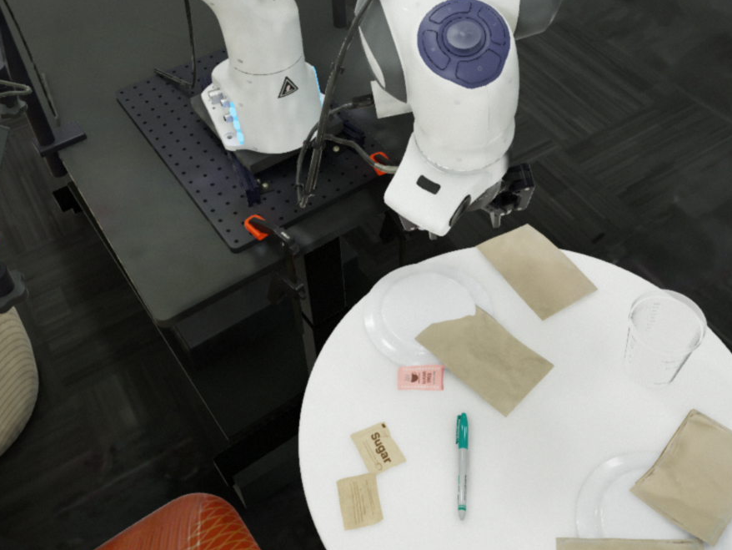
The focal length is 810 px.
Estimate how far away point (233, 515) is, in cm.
127.1
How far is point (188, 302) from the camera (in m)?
1.12
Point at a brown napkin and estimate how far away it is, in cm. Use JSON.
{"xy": [560, 283], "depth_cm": 119.5}
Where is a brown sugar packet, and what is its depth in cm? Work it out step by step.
Position in the image: (379, 446)
Opposite edges: (367, 427), (388, 469)
Size in the image = √((388 - 367)² + (469 - 427)²) = 47 px
True size ≈ 6.1 cm
Distance from the camera = focal length × true size / size in the image = 810 × 6.1 / 47 = 105.1 cm
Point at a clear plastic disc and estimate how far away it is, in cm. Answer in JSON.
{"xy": [442, 292], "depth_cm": 117.6}
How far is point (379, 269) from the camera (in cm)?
212.5
